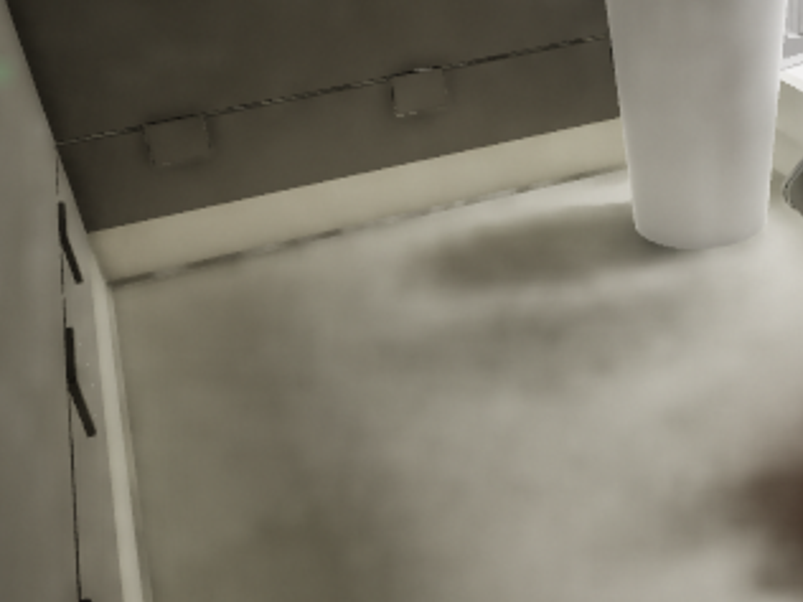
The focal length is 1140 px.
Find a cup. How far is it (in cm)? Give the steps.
Location: (707, 118)
Edges: (618, 92), (776, 92)
Size in the image = 776 − 618 = 158 px
Actual size ≈ 5.7 cm
Depth = focal length × actual size ÷ size in the image = 1140 × 5.7 ÷ 158 = 41.1 cm
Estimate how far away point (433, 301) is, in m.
0.416
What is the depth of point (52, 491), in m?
0.210
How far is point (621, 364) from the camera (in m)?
0.369
